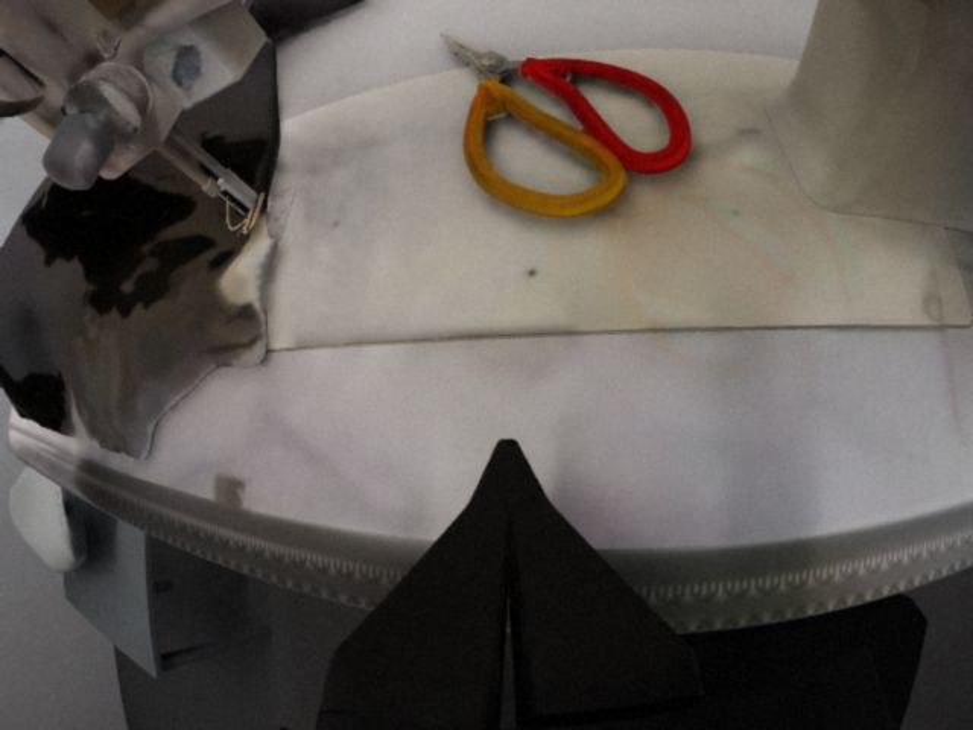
Q: Can you confirm the jaws are lined up with the surface at 695,418 to within 0.03 m? True or false?
A: False
Q: Distance, please: fingertips to the surface at 160,460.
A: Around 0.22 m
Q: What distance is the surface at 695,418 from the camera at?
A: Around 0.14 m
Q: Figure out whether the surface at 899,215 lies left or right of the hand.
A: Right
